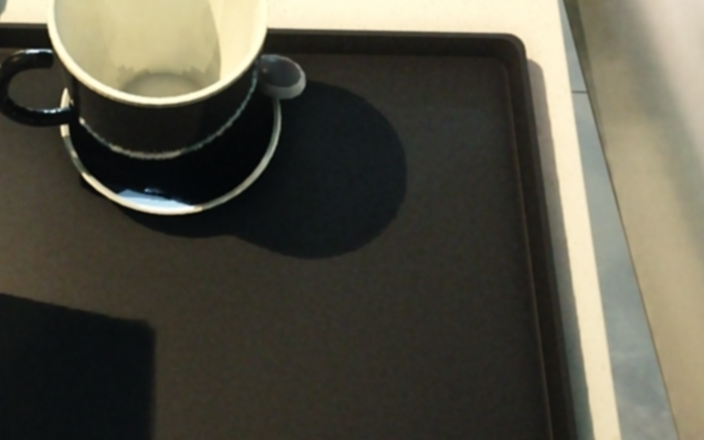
The distance from the mug at (183, 83) to point (344, 12) is 9.8 cm.
The mug at (183, 83) lies at roughly 56.3 cm from the camera.
Looking through the camera, point (64, 215) is about 54.0 cm away.
